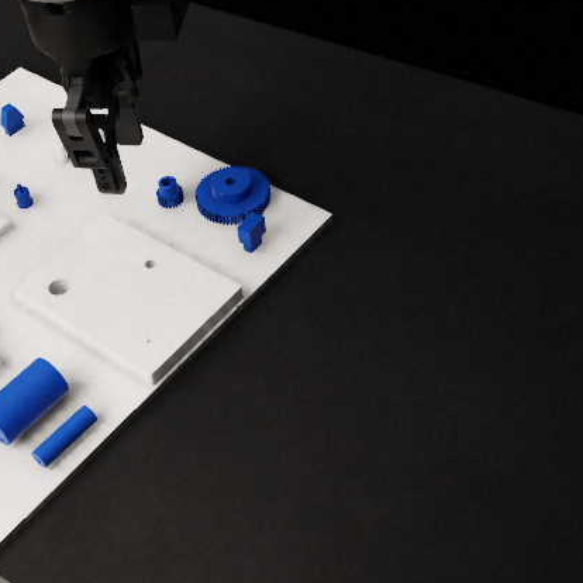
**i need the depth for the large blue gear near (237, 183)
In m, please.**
Roughly 0.836 m from the viewpoint.

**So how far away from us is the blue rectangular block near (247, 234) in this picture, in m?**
Its depth is about 0.791 m.

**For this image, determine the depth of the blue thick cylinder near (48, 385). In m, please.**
Depth: 0.700 m.

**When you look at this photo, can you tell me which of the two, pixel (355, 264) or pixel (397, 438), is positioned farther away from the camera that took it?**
Pixel (355, 264) is the farther one.

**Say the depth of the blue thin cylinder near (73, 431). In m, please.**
Roughly 0.690 m.

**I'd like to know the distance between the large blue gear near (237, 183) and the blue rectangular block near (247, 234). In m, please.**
My estimate is 0.064 m.

